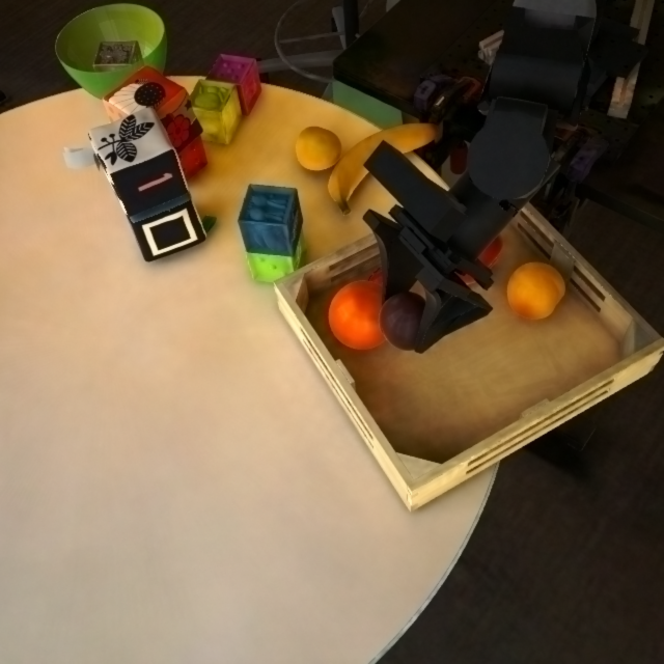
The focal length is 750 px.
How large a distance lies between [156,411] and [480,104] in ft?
1.51

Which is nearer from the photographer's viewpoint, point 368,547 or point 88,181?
point 368,547

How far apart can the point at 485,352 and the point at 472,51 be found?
0.54m

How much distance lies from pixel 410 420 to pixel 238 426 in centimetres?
18.1

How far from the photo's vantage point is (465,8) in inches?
46.89

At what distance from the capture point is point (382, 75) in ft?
3.68

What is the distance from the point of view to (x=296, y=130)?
1.03 metres

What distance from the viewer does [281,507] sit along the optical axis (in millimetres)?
742

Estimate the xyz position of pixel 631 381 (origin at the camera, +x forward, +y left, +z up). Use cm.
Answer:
(77.8, -31.0, -5.1)

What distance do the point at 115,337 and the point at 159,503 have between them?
215 mm

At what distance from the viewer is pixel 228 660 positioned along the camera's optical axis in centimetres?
67.0

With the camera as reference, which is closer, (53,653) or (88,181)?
(53,653)

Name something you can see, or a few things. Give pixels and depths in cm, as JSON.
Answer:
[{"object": "yellow orange fruit", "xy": [535, 280], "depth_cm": 78.9}, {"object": "blue block", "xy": [266, 219], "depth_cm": 80.4}, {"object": "banana", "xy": [355, 172], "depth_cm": 93.4}, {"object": "dark plum", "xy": [407, 305], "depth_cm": 67.9}]

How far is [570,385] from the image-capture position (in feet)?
2.57

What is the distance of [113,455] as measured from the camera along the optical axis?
2.581ft

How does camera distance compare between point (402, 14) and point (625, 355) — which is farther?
point (402, 14)

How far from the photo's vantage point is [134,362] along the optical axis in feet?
2.78

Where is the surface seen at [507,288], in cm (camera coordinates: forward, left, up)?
(81.7, -19.2, 4.7)
